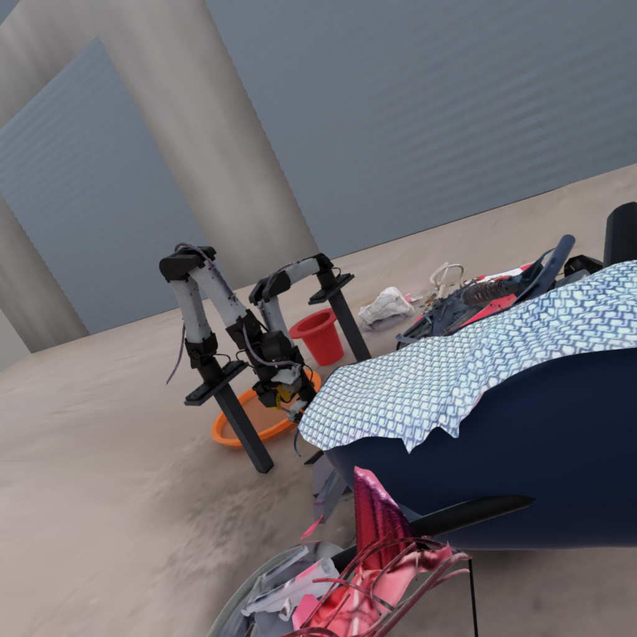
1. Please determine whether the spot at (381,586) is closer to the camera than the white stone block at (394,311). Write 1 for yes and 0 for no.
1
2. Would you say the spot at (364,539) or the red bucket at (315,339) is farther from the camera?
The red bucket at (315,339), by depth.
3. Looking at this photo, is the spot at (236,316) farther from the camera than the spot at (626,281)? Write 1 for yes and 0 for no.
1
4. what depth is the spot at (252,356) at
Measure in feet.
Close to 4.5 feet.
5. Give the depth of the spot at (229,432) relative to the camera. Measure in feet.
Looks like 6.3 feet.
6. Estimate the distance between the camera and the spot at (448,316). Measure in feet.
Around 4.8 feet.
